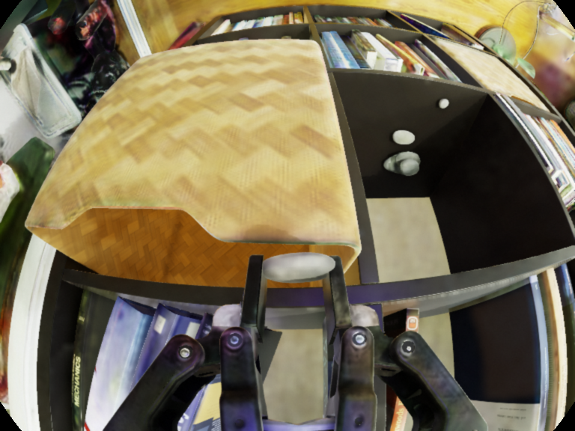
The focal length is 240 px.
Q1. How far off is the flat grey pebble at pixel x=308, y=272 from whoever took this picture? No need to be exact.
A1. ~10 centimeters.

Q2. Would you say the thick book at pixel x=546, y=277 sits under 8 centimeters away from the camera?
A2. No.

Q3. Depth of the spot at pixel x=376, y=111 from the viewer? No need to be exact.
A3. ~40 centimeters.

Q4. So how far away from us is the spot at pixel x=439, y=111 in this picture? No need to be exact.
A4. ~38 centimeters.

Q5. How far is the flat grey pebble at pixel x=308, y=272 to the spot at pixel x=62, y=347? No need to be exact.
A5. ~32 centimeters.

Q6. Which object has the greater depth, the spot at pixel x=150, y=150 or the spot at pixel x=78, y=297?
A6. The spot at pixel x=78, y=297.

